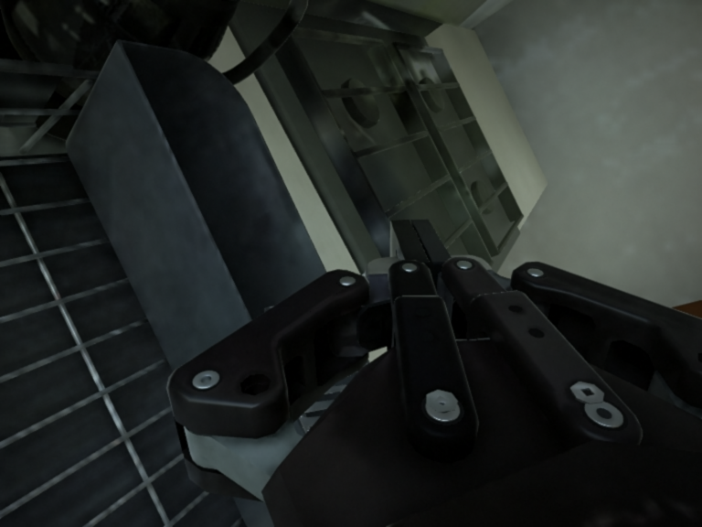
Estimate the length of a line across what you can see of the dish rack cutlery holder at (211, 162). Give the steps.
Physical size ≈ 12.0 cm
Edges: (103, 225), (267, 146)
Apparent size = √((267 - 103)² + (225 - 146)²) = 182 px
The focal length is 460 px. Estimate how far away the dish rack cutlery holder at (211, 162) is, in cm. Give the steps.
Depth = focal length × physical size / apparent size = 460 × 12.0 / 182 = 30.3 cm
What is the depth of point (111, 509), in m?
0.261
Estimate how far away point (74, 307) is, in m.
0.308
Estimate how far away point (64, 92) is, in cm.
33.9
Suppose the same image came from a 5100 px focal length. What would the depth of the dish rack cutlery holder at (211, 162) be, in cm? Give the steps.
Depth = focal length × physical size / apparent size = 5100 × 12.0 / 182 = 336.3 cm
